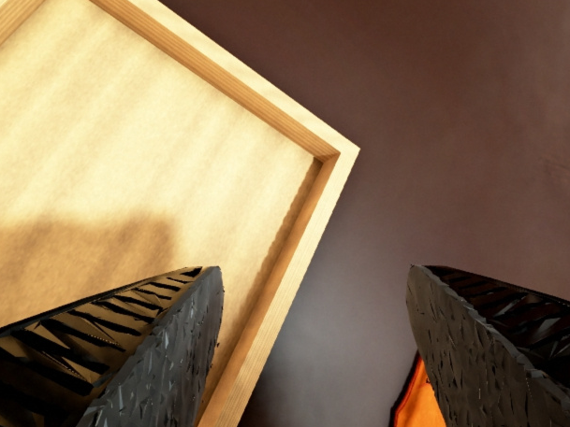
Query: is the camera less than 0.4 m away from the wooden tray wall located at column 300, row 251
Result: yes
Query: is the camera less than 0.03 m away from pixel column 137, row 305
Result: no
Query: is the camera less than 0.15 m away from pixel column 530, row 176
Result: no
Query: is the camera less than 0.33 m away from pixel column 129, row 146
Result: yes
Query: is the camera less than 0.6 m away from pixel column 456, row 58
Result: yes
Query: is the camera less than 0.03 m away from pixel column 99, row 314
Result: no
